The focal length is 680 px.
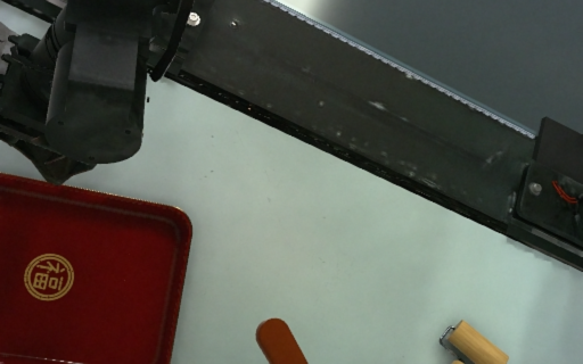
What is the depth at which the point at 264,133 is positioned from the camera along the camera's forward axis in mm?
728

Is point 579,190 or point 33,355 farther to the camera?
point 579,190

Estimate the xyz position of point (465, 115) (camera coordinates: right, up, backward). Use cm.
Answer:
(20.8, 8.0, -80.8)

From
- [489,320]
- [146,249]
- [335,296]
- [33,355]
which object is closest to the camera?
[33,355]

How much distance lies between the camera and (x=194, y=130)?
70.4 cm

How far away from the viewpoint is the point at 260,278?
68.6 cm

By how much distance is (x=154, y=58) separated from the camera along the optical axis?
2.293 ft

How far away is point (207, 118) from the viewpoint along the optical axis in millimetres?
712

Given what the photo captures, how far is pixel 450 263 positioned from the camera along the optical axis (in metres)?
0.759

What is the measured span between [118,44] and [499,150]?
54.5 cm

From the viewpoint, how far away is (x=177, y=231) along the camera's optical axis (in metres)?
0.667

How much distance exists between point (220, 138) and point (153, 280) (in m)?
0.164

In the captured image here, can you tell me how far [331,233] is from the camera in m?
0.723

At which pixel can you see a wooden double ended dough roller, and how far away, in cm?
[468, 346], 70.9 cm

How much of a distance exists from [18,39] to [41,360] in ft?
0.927

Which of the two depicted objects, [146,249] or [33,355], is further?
[146,249]

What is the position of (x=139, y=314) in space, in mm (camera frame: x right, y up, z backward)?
(-144, -125, -637)

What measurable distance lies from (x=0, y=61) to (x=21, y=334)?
0.826 ft
